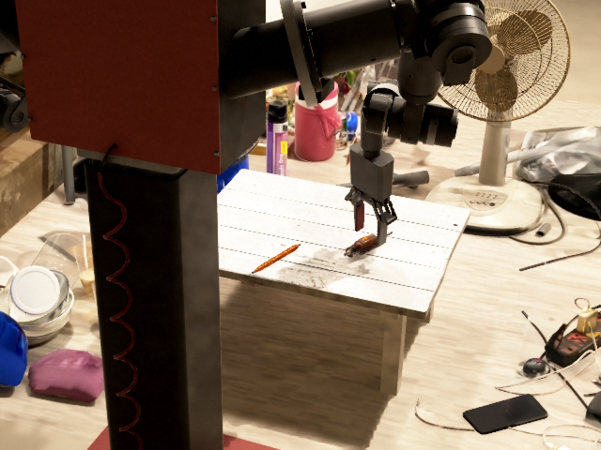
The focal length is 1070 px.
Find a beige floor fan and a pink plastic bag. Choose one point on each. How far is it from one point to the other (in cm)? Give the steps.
Beige floor fan: pixel (522, 206), depth ≈ 309.4 cm
Pink plastic bag: pixel (74, 373), depth ≈ 234.9 cm
Gap across the image ≈ 119.7 cm
Depth gap = 309.4 − 234.9 = 74.5 cm
Straight-line distance = √(gap across the image² + depth gap²) = √(119.7² + 74.5²) = 141.0 cm
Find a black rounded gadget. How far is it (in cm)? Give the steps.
Pixel: (533, 366)
Opposite edges: (522, 371), (547, 363)
Apparent span = √((547 − 522)² + (371 − 363)²) = 26 px
Actual span ≈ 6.0 cm
Depth = focal length × actual span / apparent span = 1070 × 6.0 / 26 = 246.9 cm
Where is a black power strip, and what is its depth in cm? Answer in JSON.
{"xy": [565, 348], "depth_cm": 249.1}
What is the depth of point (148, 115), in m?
1.516
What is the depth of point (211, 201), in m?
1.705
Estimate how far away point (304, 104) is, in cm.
332.7
